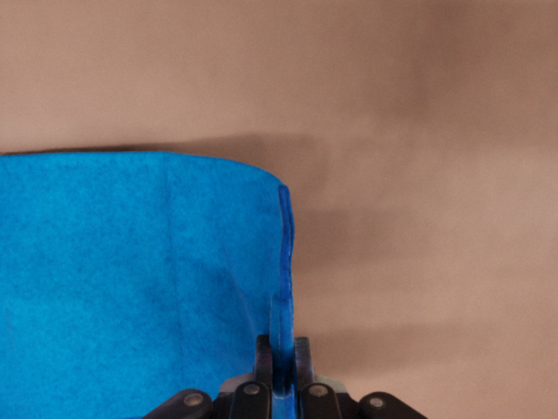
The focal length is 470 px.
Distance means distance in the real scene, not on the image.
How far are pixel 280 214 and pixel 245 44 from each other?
10.1 centimetres

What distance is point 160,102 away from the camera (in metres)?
0.237

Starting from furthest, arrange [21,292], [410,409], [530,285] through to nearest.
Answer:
[530,285] → [21,292] → [410,409]

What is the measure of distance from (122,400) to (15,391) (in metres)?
0.053

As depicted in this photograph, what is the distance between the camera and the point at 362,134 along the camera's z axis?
0.269m

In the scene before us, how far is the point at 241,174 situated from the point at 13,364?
0.154 metres

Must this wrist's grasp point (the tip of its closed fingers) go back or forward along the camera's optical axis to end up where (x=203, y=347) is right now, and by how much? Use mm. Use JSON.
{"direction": "forward", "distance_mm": 38}

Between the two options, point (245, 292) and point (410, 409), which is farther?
point (245, 292)

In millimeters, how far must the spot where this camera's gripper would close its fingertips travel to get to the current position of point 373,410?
63

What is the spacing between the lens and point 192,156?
0.217 m

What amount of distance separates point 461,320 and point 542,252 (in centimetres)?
7.3

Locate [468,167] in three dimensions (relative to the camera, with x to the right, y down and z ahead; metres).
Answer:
(0.117, -0.026, 0.293)

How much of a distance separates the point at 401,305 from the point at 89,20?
23.8cm

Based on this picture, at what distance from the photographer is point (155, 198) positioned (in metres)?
0.230

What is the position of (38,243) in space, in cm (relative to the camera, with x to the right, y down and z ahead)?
(-11.6, 1.6, 22.9)

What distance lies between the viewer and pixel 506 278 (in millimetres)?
320

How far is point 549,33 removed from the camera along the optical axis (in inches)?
11.28

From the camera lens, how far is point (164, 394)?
258 millimetres

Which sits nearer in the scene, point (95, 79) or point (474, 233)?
point (95, 79)

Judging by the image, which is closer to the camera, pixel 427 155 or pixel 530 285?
pixel 427 155

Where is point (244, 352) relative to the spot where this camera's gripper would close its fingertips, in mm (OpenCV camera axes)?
(-17, 5, 17)

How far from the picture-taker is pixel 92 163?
223 mm

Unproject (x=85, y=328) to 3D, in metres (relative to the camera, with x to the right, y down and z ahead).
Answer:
(-0.100, 0.061, 0.243)

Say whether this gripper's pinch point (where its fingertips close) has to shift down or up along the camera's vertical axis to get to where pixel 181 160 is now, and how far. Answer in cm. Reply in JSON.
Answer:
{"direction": "up", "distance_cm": 8.5}

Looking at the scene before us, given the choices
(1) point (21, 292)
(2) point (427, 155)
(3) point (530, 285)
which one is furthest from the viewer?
(3) point (530, 285)

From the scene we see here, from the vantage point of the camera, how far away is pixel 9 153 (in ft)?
0.736

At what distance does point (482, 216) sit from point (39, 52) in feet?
0.874
